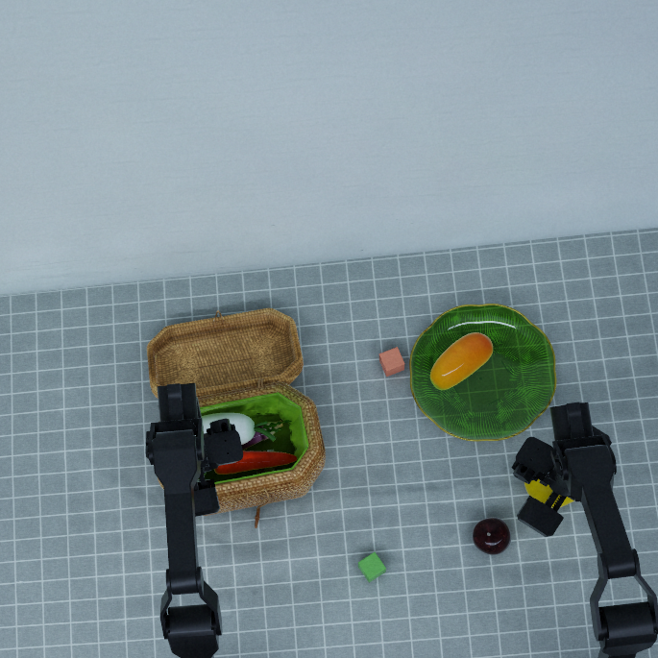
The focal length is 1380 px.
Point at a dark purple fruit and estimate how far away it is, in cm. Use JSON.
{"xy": [486, 540], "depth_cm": 226.3}
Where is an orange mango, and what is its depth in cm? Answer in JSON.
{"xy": [461, 359], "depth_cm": 232.3}
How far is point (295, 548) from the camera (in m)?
2.351
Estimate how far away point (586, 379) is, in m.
2.360
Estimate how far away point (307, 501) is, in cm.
236.9
